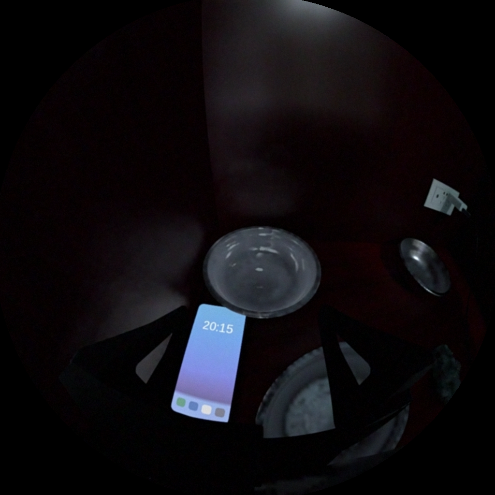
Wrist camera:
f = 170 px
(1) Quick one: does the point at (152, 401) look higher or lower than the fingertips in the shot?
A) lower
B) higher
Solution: A
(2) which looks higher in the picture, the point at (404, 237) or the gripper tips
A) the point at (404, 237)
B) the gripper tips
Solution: A
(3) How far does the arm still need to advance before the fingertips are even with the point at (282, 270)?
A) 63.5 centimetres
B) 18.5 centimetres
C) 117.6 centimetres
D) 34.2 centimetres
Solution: B
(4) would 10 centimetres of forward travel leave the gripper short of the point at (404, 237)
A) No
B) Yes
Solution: B
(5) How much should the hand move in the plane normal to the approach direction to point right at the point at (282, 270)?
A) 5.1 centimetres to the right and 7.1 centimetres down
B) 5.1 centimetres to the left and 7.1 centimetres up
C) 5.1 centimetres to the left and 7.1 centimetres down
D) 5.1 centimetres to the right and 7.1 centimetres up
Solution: A
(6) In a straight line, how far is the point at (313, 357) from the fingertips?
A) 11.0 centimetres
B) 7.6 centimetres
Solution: A
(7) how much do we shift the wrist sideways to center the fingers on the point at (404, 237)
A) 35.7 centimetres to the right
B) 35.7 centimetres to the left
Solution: A
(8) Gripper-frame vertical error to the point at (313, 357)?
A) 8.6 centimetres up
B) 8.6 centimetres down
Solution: B
